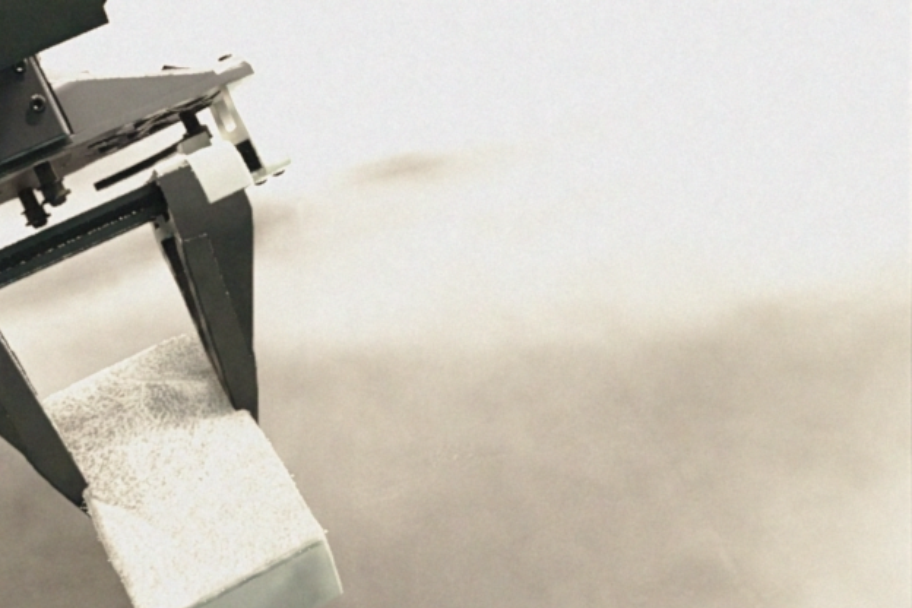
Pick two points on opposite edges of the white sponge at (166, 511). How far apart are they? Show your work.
Real size ≈ 5.8 cm
Edges: (103, 543), (277, 456)
Size in pixels = √((277 − 103)² + (543 − 456)²) = 195 px
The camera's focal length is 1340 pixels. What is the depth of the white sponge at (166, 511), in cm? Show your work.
Depth = focal length × real size / size in pixels = 1340 × 5.8 / 195 = 39.9 cm
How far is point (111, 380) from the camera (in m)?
0.443
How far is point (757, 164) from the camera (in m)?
0.555
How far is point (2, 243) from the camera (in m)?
0.607
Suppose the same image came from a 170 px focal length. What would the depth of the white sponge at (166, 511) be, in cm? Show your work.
Depth = focal length × real size / size in pixels = 170 × 5.8 / 195 = 5.1 cm
